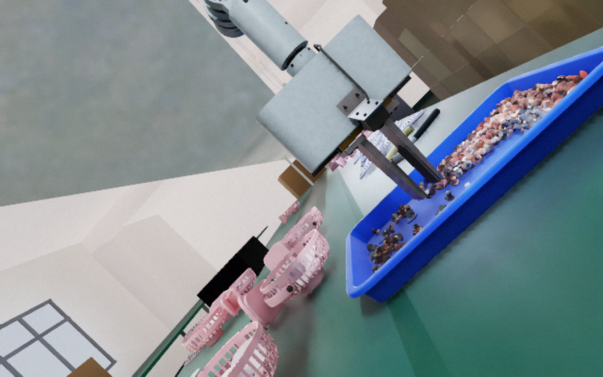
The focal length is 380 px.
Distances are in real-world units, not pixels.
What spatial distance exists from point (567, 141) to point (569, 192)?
9.2 cm

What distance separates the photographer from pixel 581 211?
0.867ft

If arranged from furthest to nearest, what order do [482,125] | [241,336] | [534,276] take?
[482,125]
[241,336]
[534,276]

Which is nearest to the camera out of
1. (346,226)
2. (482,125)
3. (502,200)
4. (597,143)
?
(597,143)

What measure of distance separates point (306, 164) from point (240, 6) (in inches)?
7.00

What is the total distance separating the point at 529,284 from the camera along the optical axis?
0.251 metres

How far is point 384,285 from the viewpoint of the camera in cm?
39.9

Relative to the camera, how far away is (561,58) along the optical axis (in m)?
0.576

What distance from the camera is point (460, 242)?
375 mm

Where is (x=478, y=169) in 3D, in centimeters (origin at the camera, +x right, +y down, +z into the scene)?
(22.7, -2.5, 48.3)

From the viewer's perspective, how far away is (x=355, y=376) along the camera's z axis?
339mm

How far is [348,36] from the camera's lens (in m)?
0.390

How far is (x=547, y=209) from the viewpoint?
29.9 centimetres

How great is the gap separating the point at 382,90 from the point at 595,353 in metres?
0.284

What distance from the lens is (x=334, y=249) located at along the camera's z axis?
827mm

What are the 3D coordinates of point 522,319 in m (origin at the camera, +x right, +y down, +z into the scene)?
(0.135, 0.081, 0.231)

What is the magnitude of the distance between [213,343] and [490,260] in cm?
102.5

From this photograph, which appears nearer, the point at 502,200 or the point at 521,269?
the point at 521,269

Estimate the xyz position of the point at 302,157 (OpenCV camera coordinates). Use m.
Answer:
(0.001, -0.032, 0.393)

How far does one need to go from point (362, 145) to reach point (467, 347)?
0.216 m

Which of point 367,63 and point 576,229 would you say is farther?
point 367,63

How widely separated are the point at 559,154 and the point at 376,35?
0.212 meters
